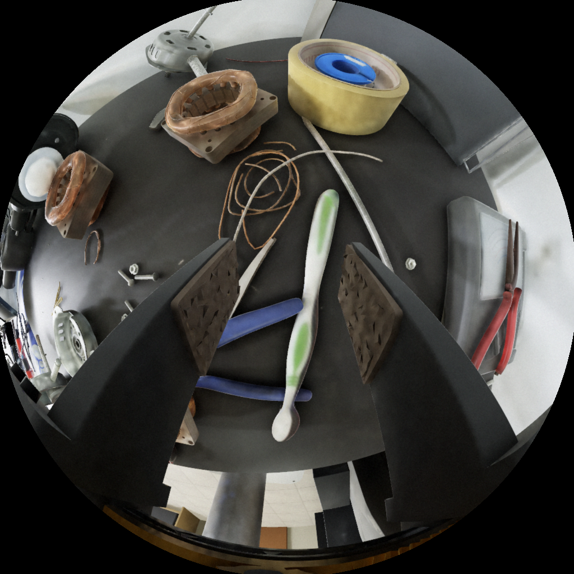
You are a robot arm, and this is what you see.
Distance from the red handled pliers at x=510, y=288 to the metal tweezers at x=255, y=263? No need to be exact.
=> roughly 21 cm
what depth is pixel x=393, y=126 at
No need to be exact.
=> Close to 13 cm.
What's the depth of the red handled pliers at x=510, y=288 in this frame? No need to be exact.
=> About 9 cm.
Tell me the distance between the yellow tape roll at x=311, y=96 and the grey motor end housing at x=78, y=340. No need to be exact.
=> Somewhere around 33 cm.
What is the depth value of the white green toothbrush at x=308, y=318? No need to be exact.
=> About 13 cm.
Check which of the metal tweezers at x=255, y=263 and pixel x=345, y=271 is farther from the camera.
=> the metal tweezers at x=255, y=263
